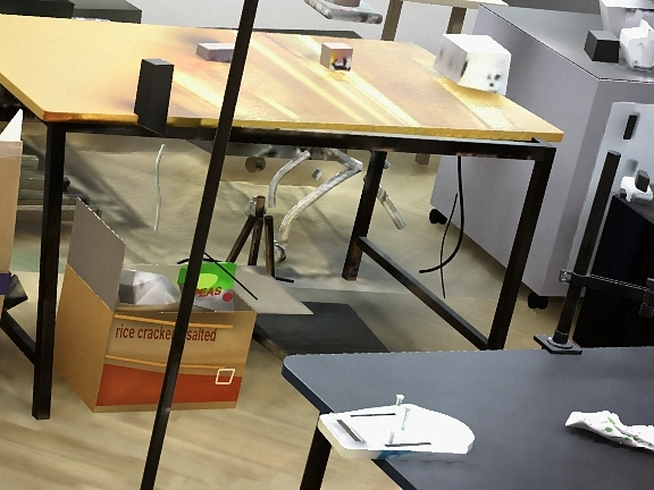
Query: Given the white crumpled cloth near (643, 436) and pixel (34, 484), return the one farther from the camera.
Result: pixel (34, 484)
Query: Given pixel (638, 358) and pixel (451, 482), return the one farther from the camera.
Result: pixel (638, 358)
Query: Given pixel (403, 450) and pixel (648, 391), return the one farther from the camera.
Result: pixel (648, 391)
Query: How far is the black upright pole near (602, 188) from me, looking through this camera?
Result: 13.3 ft
